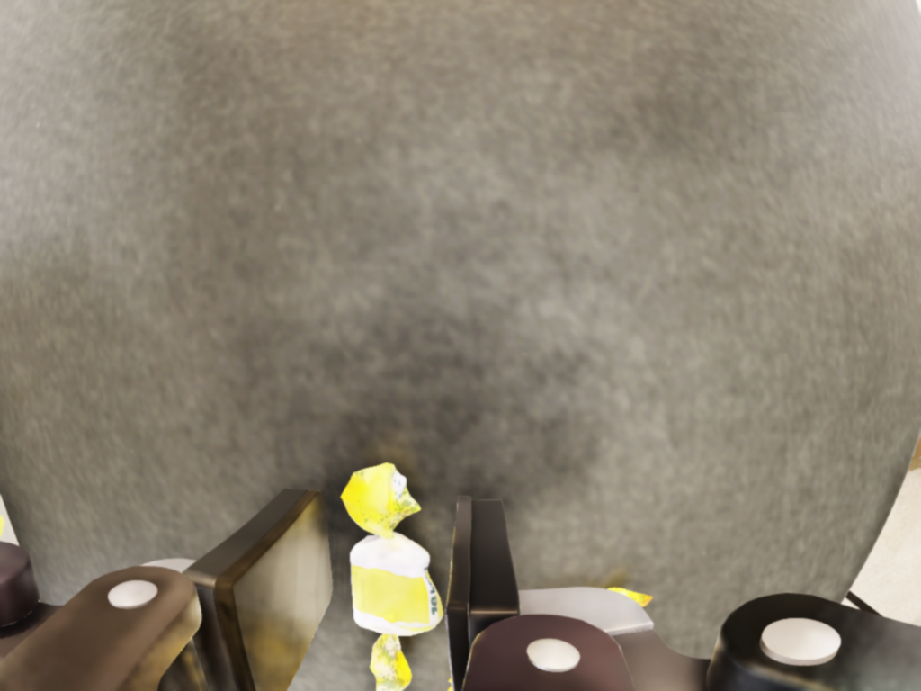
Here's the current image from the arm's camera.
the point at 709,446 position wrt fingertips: Right by 6.2 cm; up by 1.4 cm; forward by 1.0 cm.
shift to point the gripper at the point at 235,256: Left by 3.2 cm; up by 5.1 cm.
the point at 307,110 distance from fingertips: 8.3 cm.
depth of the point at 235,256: 8.3 cm.
